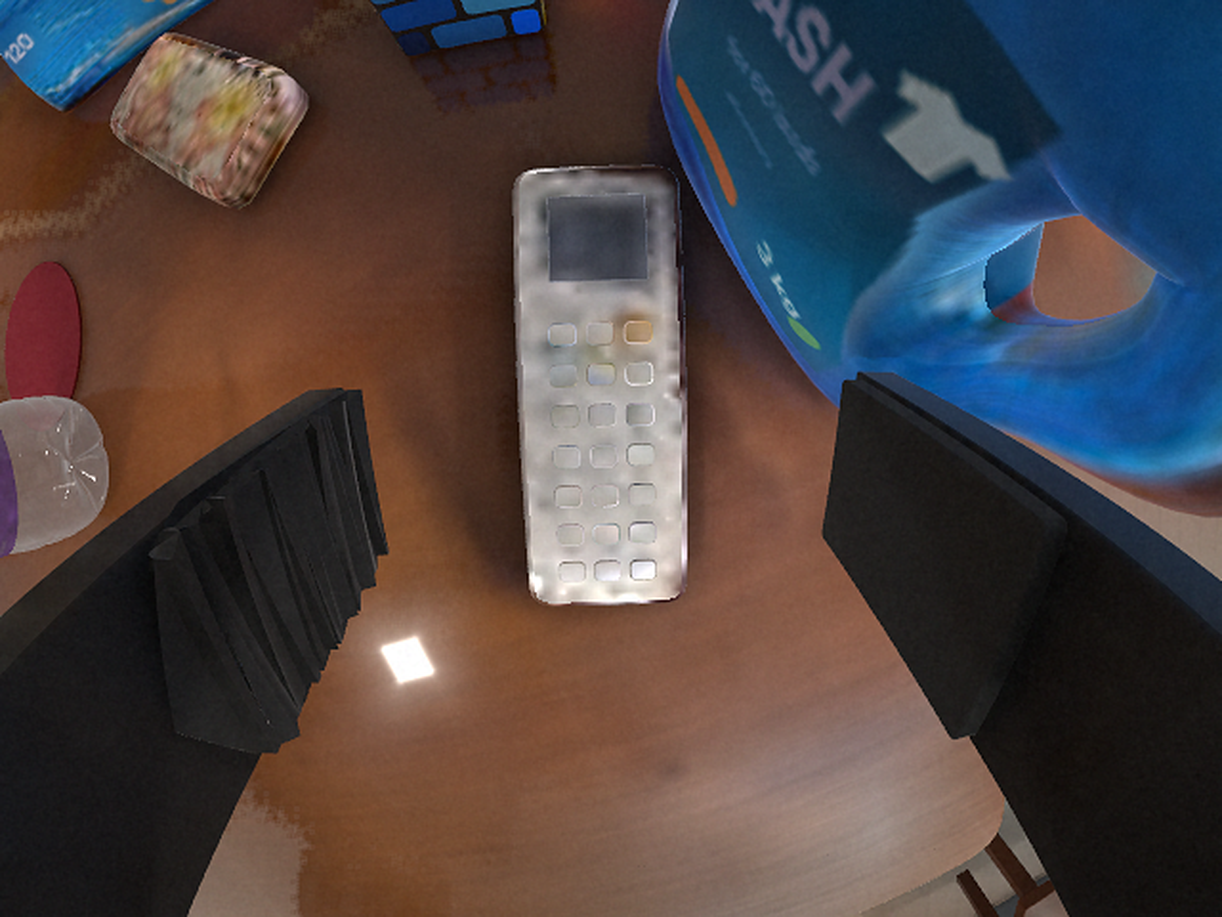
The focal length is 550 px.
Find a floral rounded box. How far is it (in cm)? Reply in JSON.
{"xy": [233, 115], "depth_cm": 13.9}
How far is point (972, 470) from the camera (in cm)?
4.6
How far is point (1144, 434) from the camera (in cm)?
6.4
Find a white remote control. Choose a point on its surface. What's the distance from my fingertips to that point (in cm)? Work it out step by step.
Where the fingertips would meet: at (603, 469), depth ≈ 8.1 cm
White remote control: at (569, 402), depth ≈ 16.1 cm
Ahead = object depth − fingertip depth = 16.1 − 8.1 = 8.0 cm
Right of the fingertips ≈ -1.1 cm
Down from the fingertips ≈ -1.8 cm
Straight-line distance = √(ahead² + right² + down²) = √(8.0² + (-1.1)² + (-1.8)²) = 8.3 cm
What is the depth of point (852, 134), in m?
0.079
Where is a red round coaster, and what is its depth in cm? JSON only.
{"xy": [54, 341], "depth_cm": 16.6}
